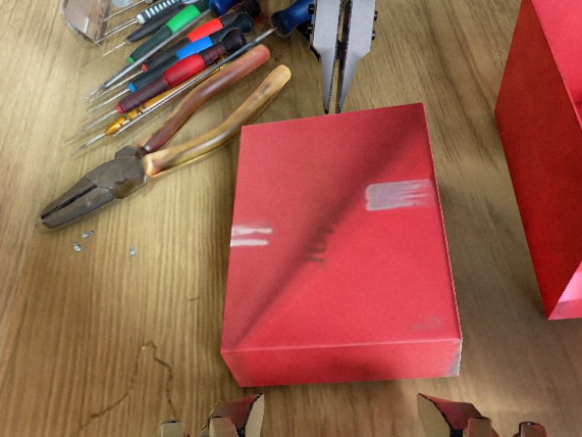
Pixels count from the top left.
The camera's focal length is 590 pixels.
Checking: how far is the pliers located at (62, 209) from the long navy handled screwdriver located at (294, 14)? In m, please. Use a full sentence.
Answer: Taking depth into account, the pliers located at (62, 209) and the long navy handled screwdriver located at (294, 14) are 0.197 meters apart.
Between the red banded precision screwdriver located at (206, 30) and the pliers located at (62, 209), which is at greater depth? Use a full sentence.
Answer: When the red banded precision screwdriver located at (206, 30) and the pliers located at (62, 209) are compared by camera distance, the farther is the red banded precision screwdriver.
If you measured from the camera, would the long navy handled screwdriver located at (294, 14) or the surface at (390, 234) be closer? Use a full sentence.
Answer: Of the two, the long navy handled screwdriver located at (294, 14) and the surface at (390, 234), the one nearest the camera is the surface at (390, 234).
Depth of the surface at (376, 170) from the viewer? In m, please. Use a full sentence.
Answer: The range from the camera to the surface at (376, 170) is 0.276 meters.
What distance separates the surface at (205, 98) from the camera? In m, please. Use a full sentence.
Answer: Seen from the camera, the surface at (205, 98) lies at a depth of 0.379 meters.
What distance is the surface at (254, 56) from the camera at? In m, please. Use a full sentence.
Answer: The distance from the camera to the surface at (254, 56) is 0.386 meters.
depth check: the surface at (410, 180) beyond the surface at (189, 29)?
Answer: nope
